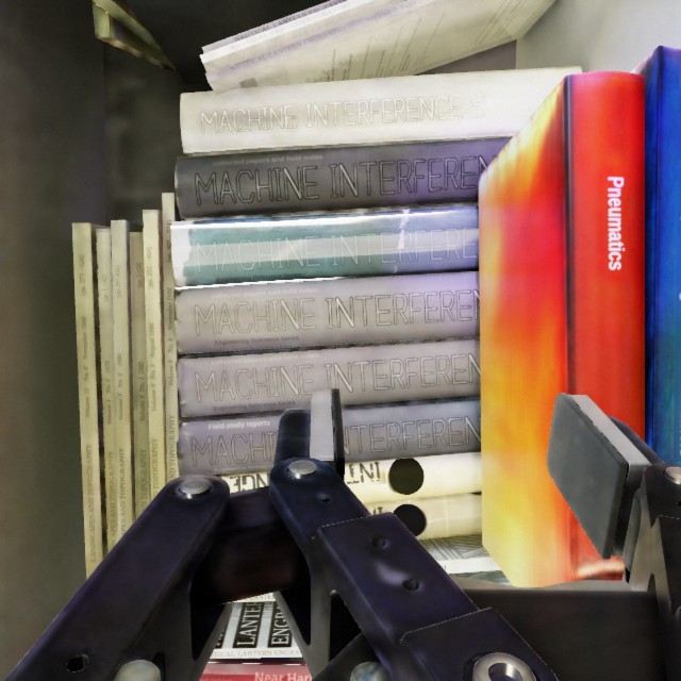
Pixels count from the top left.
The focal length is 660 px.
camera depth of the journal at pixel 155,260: 41.4 centimetres
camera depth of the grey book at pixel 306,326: 41.8 centimetres
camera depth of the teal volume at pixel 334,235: 41.1 centimetres
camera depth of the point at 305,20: 35.8 centimetres
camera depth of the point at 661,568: 9.1 centimetres
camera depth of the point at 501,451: 35.5 centimetres
